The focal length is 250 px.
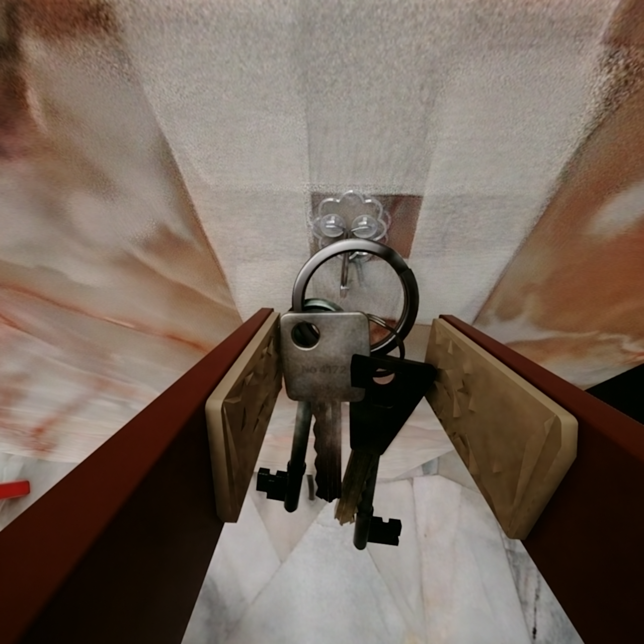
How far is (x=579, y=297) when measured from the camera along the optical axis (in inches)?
3.86

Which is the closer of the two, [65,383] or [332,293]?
[332,293]

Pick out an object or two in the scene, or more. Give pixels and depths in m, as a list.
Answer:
- key ring (351,372): 0.061 m

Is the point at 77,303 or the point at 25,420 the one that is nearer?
the point at 77,303

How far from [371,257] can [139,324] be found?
0.120m

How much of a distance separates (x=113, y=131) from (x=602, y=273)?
15.8 cm

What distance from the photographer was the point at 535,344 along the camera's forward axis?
0.126 meters

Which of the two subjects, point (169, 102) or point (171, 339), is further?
point (171, 339)

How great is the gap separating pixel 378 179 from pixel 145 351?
15.8 cm

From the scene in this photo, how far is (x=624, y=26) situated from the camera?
44 millimetres

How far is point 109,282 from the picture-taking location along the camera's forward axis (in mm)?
103

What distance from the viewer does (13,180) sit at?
7.1cm

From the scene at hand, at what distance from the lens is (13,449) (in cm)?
50.2

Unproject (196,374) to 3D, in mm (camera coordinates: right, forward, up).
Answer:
(-18, 34, -7)

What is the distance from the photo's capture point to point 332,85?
52mm

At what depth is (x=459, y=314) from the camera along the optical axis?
0.110 m

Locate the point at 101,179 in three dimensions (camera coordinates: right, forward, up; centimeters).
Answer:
(-6.3, 7.0, 4.0)

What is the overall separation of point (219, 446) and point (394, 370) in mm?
42
